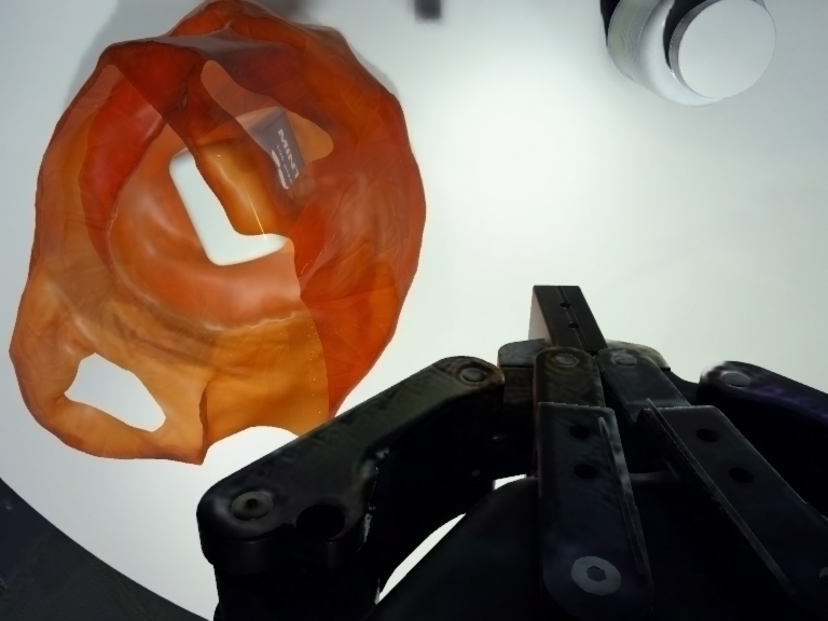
To face the spot at pixel (727, 52) head-on, the arm should shift in its camera frame up.
The TCP must translate sideways to align with the orange plastic bag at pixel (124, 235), by 223 millimeters left.
To center the spot at pixel (693, 22) on the tool axis, the gripper moves 73 millimeters right and 68 millimeters up.
The distance from the fingertips to the spot at pixel (701, 230) is 280 millimeters.
